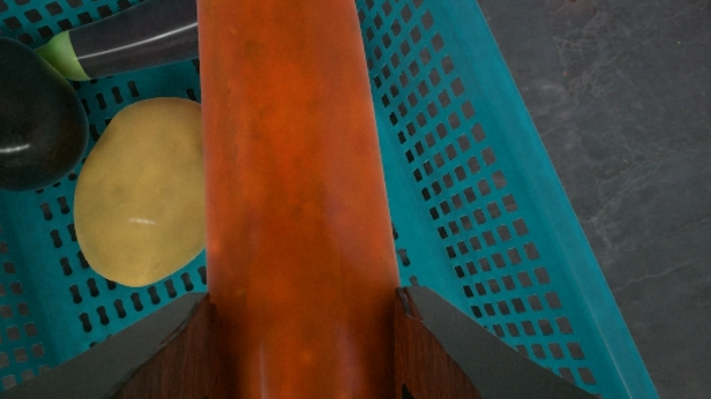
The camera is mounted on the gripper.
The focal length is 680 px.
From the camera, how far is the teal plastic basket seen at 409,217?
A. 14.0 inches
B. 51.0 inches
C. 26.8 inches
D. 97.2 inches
A

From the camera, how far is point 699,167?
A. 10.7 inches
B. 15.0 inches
B

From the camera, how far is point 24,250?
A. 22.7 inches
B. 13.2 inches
B

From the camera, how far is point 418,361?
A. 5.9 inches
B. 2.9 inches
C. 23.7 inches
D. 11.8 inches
B

